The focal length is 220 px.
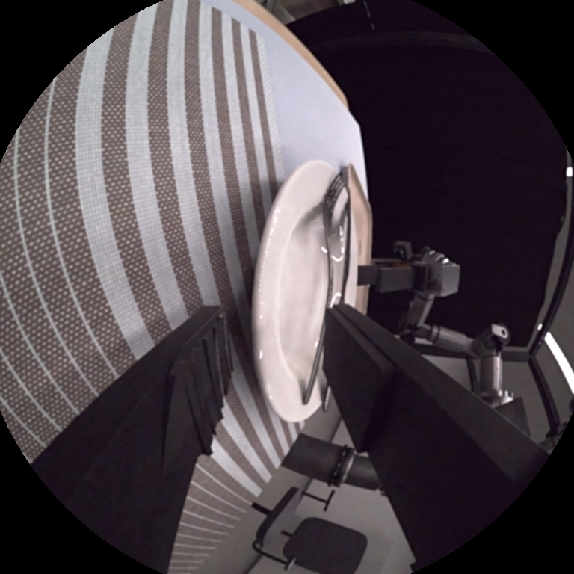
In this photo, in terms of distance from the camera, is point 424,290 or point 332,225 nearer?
point 332,225

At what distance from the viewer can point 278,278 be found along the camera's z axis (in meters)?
0.106

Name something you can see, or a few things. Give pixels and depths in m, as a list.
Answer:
- silver steak knife [348,224]: 0.197 m
- silver fork [329,210]: 0.168 m

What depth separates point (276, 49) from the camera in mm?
123

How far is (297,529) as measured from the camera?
818 mm

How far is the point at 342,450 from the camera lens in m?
0.461

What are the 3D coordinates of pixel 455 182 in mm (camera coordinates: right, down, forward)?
(938, -580, 840)

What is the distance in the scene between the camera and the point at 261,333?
0.279 ft

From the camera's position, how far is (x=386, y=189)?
1069 mm

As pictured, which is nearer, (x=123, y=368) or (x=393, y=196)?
(x=123, y=368)

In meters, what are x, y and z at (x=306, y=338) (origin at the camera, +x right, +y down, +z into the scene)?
(0.019, 0.050, 0.201)

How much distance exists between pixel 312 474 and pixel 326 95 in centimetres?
84.9

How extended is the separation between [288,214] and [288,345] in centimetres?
10.5

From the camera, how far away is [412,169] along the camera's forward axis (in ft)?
3.077

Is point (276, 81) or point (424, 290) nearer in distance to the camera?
point (276, 81)

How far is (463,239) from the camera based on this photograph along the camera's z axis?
1.001 m

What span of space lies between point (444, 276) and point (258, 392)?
27.4 cm

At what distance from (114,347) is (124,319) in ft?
0.040
